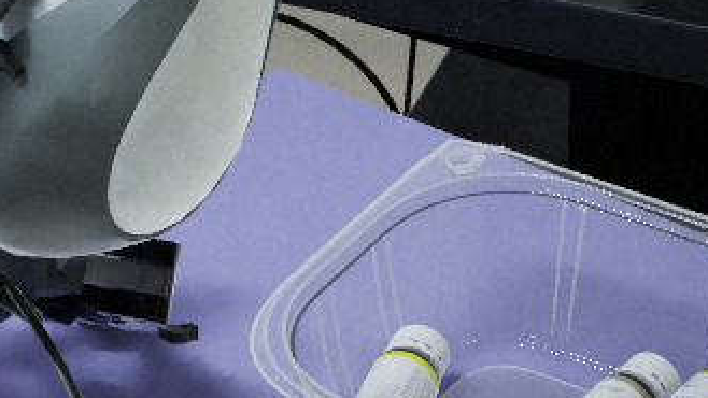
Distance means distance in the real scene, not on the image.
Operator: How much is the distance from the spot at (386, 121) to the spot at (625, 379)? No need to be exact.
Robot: ~0.2 m.
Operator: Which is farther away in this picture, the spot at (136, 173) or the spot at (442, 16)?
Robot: The spot at (442, 16).
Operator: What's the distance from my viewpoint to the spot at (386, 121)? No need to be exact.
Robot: ~1.8 m.
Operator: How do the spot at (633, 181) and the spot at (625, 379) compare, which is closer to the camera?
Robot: The spot at (625, 379).
